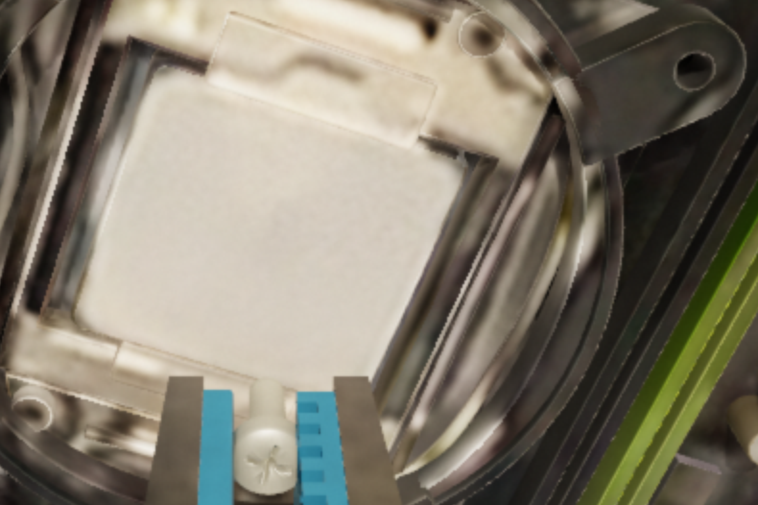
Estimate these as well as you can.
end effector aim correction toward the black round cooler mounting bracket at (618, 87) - 4.0cm right and 3.0cm up
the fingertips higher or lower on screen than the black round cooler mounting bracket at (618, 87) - lower
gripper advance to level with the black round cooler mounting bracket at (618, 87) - 3.1cm
